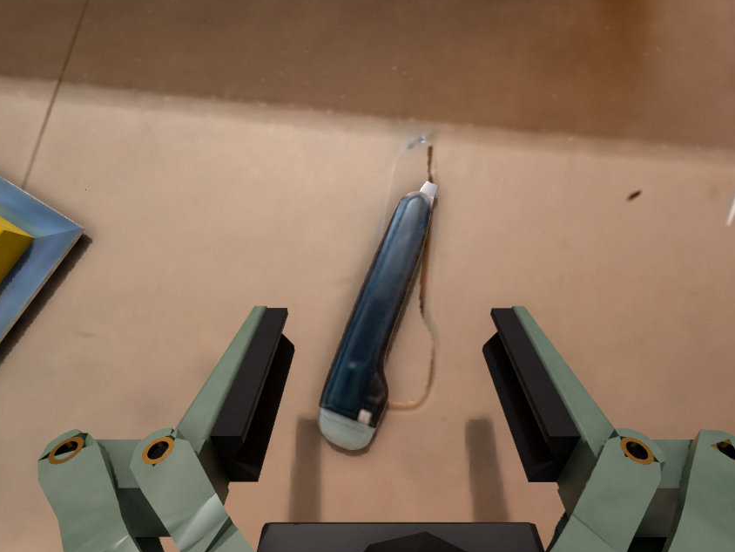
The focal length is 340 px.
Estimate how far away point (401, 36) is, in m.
0.222
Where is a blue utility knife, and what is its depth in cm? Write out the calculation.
Location: (367, 335)
Endpoints: (338, 445), (425, 183)
Size in pixels = sqrt((425 - 338)^2 + (445 - 183)^2) = 276 px
Physical size ≈ 14.8 cm
Distance from the camera = focal length * physical size / size in pixels = 340 * 14.8 / 276 = 18.2 cm
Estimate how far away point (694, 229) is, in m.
0.201
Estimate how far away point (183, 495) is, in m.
0.066
